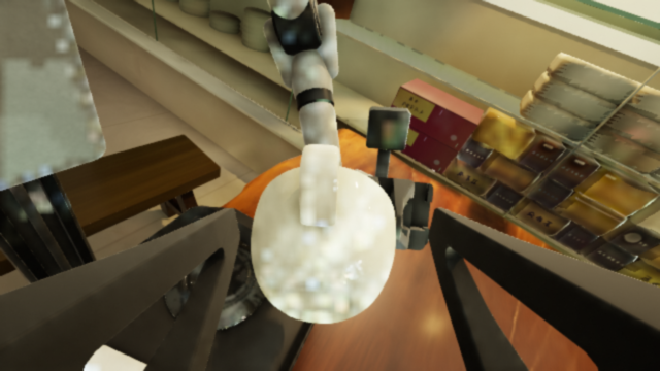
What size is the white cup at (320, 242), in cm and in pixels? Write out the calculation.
Real span ≈ 9.5 cm
Edges: (267, 298), (377, 184)
Span in the image = √((377 - 267)² + (298 - 184)²) = 158 px
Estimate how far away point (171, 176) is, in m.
0.910
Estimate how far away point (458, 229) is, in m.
0.078
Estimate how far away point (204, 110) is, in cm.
169.0
